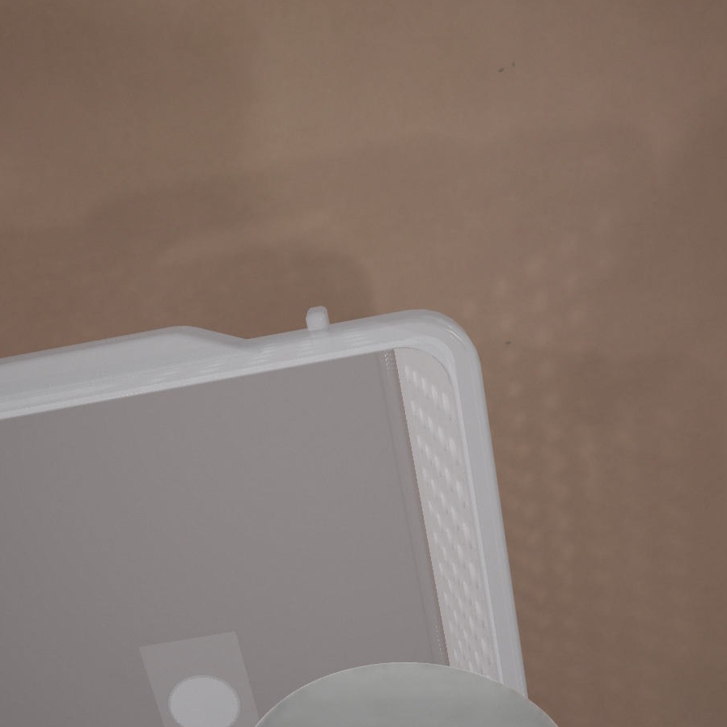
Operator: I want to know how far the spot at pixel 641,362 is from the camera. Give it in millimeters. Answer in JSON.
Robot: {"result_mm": 233}
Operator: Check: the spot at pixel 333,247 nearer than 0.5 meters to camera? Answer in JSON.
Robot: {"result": true}
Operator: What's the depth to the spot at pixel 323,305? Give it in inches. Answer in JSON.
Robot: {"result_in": 8.9}
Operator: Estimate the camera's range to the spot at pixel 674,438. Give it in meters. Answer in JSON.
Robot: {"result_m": 0.240}
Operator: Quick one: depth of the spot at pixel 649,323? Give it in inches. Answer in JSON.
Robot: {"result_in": 9.0}
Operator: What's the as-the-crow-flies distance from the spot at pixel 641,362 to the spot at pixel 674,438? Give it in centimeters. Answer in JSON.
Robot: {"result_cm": 2.9}
